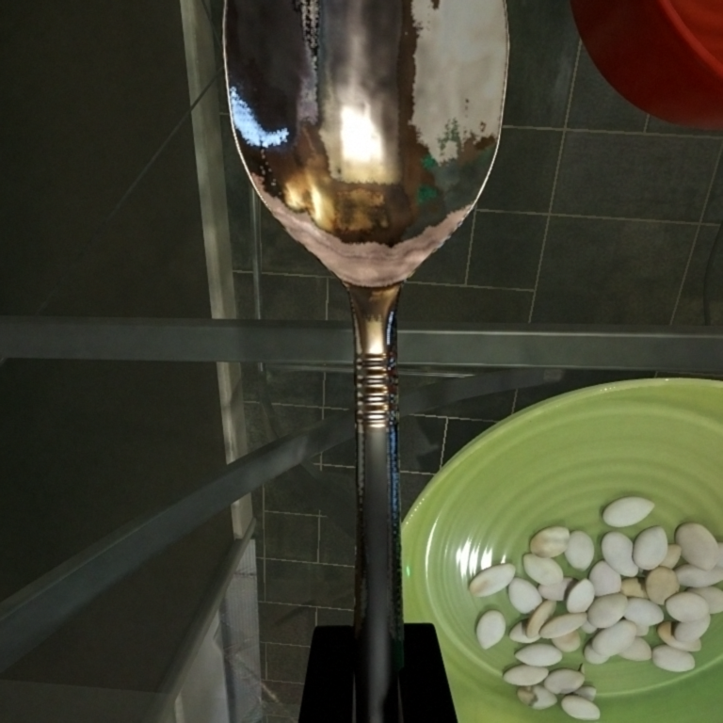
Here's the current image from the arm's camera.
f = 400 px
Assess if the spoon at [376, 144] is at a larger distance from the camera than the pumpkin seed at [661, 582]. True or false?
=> False
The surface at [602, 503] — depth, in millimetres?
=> 163 mm
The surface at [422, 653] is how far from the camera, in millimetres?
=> 62 mm
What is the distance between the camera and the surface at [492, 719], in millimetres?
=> 187 mm
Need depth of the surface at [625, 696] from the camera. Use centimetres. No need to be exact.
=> 19 cm
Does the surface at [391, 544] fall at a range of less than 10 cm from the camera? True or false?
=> True
